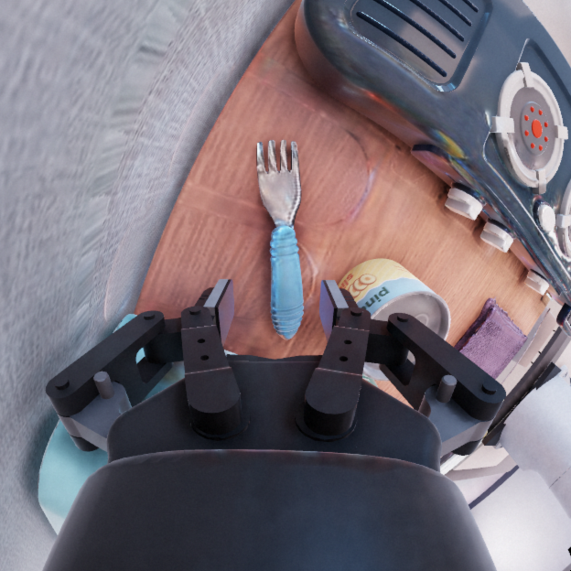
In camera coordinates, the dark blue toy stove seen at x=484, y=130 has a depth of 12 centimeters.
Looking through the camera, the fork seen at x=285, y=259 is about 18 centimeters away.
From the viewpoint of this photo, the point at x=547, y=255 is 17 centimeters away.
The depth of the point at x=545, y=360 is 31 centimeters.
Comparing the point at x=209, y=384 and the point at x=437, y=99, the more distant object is the point at x=437, y=99.
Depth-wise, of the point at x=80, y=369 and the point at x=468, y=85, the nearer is the point at x=80, y=369.
